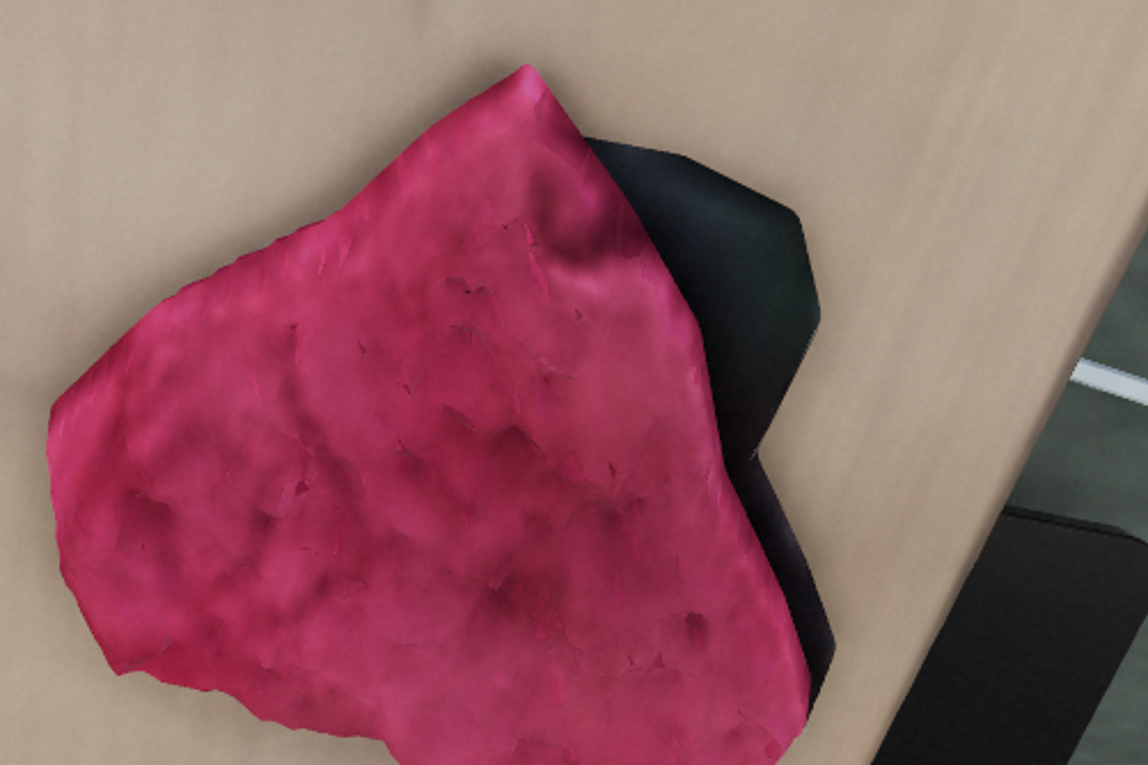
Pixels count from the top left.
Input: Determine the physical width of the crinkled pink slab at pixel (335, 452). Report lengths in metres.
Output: About 0.152 m
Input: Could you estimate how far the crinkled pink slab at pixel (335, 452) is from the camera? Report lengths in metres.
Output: About 0.178 m
